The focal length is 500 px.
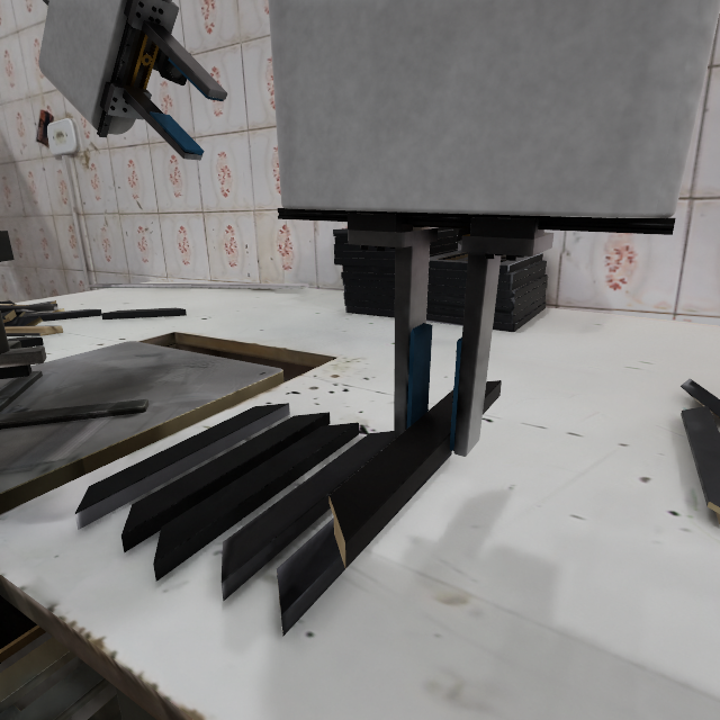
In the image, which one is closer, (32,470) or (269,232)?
(32,470)

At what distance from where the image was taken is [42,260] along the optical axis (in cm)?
151.2

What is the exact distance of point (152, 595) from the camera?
0.216m

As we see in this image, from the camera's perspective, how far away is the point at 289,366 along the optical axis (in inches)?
26.89

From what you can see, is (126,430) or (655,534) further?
(126,430)

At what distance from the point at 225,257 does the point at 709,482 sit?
1010 mm

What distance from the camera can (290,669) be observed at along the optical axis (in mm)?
181

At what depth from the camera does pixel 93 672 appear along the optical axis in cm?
87.9

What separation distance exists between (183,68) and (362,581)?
1.325 feet

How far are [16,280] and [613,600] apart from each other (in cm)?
189.7

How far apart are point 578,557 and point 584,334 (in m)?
0.442

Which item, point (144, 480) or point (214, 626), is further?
point (144, 480)

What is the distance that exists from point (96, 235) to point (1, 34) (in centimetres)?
57.9

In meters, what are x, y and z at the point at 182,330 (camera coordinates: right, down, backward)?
(-0.241, -0.041, -0.686)

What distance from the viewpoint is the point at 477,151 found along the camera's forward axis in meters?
0.175

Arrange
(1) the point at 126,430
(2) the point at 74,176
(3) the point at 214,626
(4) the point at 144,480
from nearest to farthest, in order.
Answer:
(3) the point at 214,626, (4) the point at 144,480, (1) the point at 126,430, (2) the point at 74,176

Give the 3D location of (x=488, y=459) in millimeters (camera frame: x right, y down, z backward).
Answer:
(84, 65, -327)

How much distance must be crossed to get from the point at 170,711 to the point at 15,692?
0.957 metres

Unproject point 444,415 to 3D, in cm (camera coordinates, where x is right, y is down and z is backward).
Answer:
(4.2, 2.7, -24.7)

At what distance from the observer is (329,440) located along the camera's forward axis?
1.084 ft

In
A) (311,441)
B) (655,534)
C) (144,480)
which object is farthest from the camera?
(311,441)

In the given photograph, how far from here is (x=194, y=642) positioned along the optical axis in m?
0.193

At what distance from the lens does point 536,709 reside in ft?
0.550
